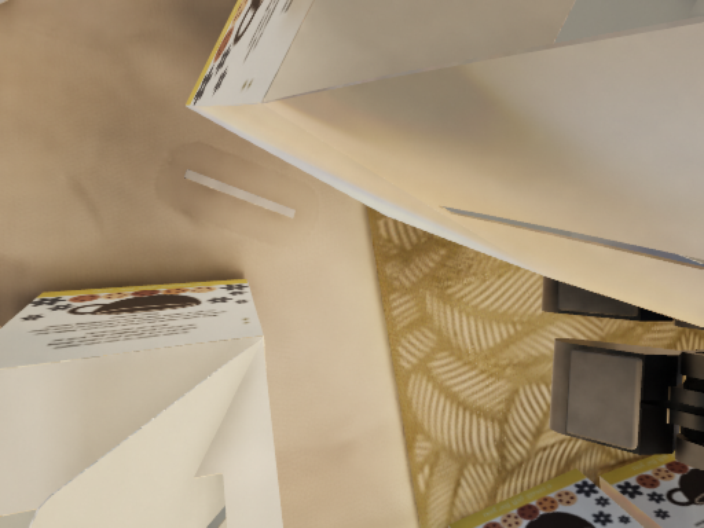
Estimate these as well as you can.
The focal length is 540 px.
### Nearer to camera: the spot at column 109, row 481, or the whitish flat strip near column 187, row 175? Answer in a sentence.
The spot at column 109, row 481 is nearer.

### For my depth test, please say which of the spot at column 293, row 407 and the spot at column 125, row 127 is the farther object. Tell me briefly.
The spot at column 293, row 407, by depth.

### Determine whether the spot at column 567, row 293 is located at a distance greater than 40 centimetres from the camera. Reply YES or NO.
NO

